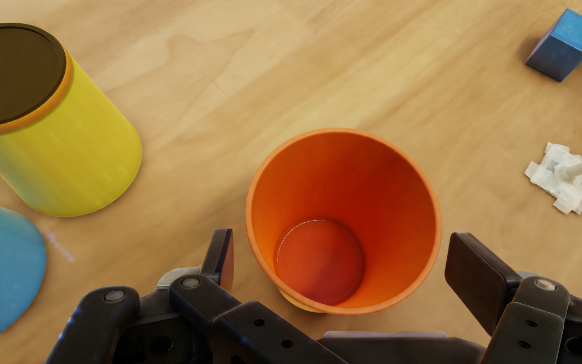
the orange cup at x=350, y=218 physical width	7.7 centimeters
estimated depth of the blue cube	28.9 centimeters
